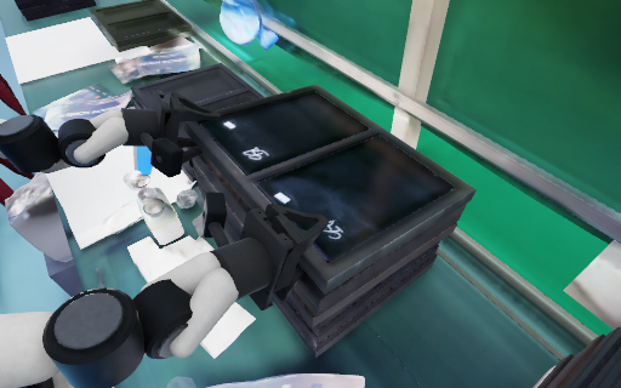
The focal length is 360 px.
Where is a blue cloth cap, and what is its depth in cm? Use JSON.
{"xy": [246, 24], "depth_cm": 90.0}
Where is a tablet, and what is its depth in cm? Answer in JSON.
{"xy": [262, 127], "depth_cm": 63.4}
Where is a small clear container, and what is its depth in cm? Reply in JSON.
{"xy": [134, 181], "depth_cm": 72.3}
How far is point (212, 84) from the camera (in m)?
1.123
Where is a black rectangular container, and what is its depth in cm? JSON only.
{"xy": [362, 255], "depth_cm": 43.6}
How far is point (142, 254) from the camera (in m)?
0.757
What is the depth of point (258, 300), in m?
0.406
